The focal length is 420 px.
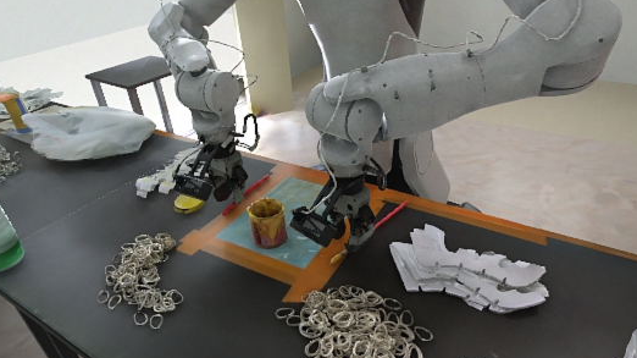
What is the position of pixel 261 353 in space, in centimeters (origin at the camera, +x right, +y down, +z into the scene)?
(-8.1, 25.0, 60.0)

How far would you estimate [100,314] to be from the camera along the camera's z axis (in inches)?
26.83

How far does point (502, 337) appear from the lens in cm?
59.6

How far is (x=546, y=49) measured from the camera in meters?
0.518

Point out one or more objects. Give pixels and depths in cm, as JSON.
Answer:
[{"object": "glue can", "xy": [261, 211], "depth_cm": 81.8}, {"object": "whitish plastic bag", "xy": [87, 125], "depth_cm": 120.8}]

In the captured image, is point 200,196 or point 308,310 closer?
point 308,310

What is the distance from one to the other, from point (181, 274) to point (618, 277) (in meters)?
0.733

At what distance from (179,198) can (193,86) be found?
304mm

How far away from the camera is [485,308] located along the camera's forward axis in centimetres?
64.2

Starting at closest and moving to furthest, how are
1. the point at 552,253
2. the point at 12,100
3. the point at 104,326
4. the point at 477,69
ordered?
the point at 477,69, the point at 104,326, the point at 552,253, the point at 12,100

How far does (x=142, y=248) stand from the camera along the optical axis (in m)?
0.781

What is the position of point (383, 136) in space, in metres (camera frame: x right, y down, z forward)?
(0.098, -0.064, 0.632)

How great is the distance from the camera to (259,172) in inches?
40.98

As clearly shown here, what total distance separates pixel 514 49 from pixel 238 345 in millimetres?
556

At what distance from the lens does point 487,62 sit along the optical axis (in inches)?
21.49

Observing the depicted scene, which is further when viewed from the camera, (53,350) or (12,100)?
(12,100)

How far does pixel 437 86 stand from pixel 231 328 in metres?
0.463

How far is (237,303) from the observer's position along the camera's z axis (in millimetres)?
683
